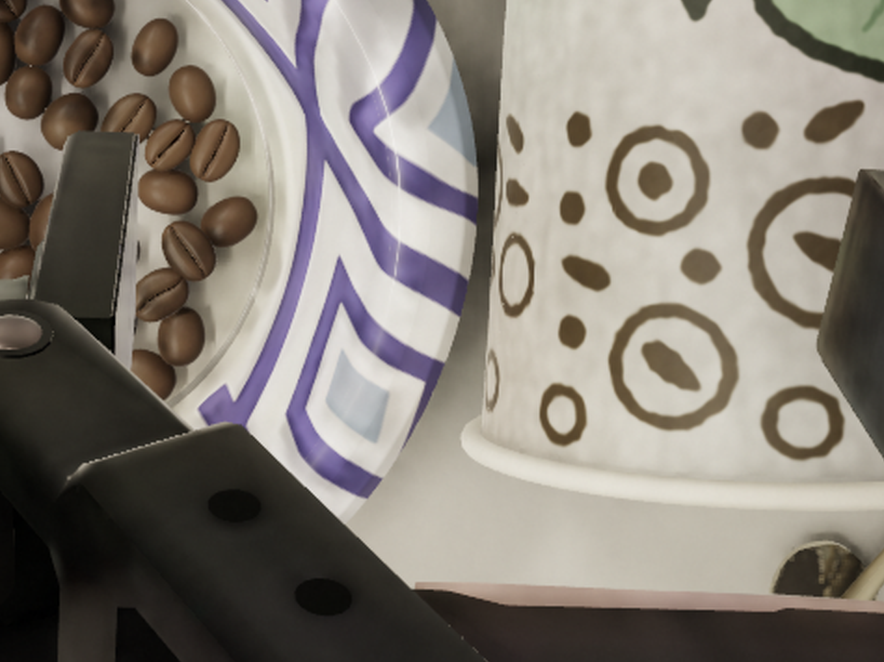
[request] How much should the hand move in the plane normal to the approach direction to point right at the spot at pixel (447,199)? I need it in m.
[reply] right by 0.010m; down by 0.038m
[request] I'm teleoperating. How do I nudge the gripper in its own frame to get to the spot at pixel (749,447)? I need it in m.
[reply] right by 0.044m; down by 0.049m; forward by 0.028m
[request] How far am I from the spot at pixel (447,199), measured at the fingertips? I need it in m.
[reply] around 0.088m
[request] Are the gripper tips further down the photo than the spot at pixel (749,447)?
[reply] no
